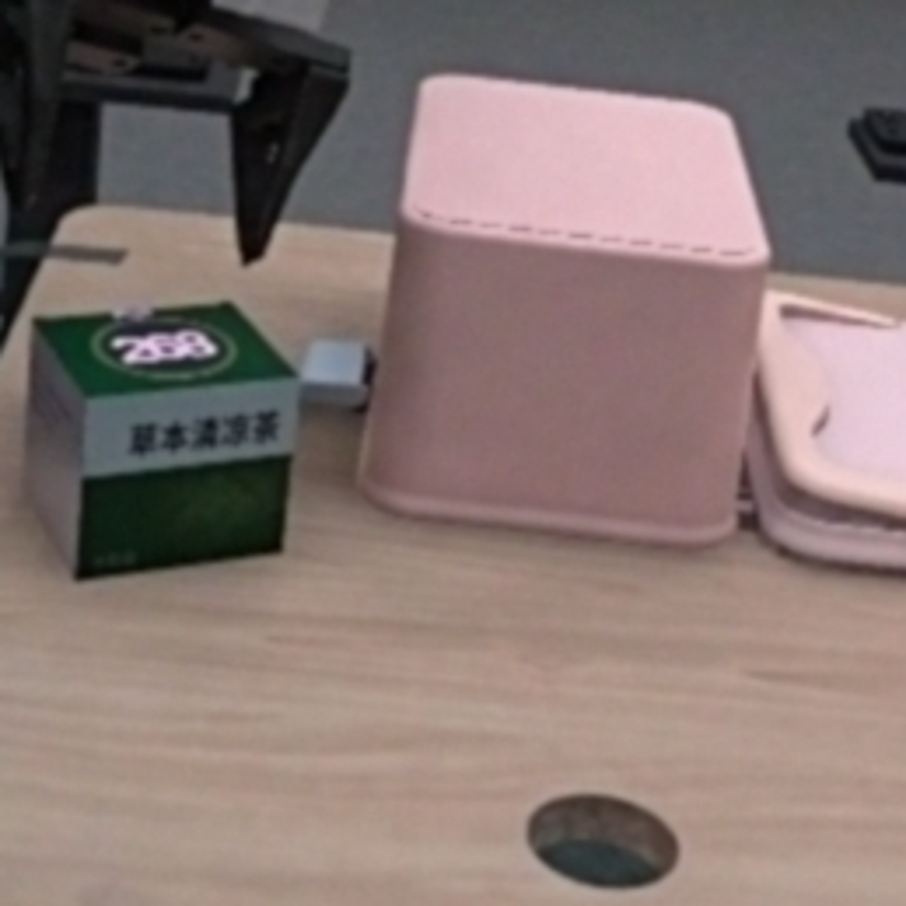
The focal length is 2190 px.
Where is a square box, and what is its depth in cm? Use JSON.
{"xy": [141, 453], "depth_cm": 79.9}
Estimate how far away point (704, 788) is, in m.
0.728
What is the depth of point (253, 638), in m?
0.784
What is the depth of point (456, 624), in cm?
80.9
